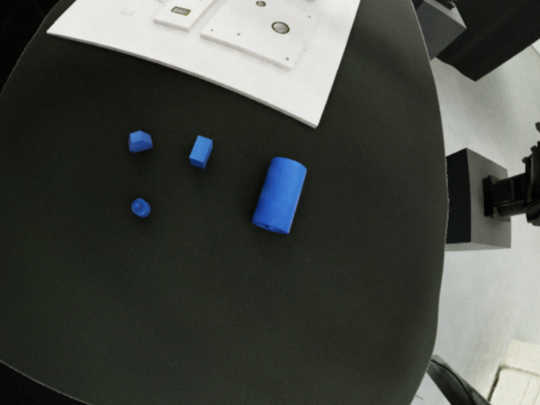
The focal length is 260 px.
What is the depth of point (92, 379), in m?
0.187
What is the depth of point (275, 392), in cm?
20.9
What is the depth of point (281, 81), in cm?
25.8
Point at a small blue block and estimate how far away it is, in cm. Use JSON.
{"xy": [139, 142], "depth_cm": 21.2}
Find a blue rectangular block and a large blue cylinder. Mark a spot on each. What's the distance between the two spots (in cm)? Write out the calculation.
Blue rectangular block: pixel (200, 157), depth: about 21.3 cm
Large blue cylinder: pixel (276, 205), depth: about 20.7 cm
Gap in the image plane: about 7.3 cm
Depth gap = 21.3 - 20.7 = 0.6 cm
Straight-line distance = sqrt(gap in the image plane^2 + depth gap^2) = sqrt(7.3^2 + 0.6^2) = 7.3 cm
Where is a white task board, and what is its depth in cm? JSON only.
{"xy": [297, 38], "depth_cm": 26.2}
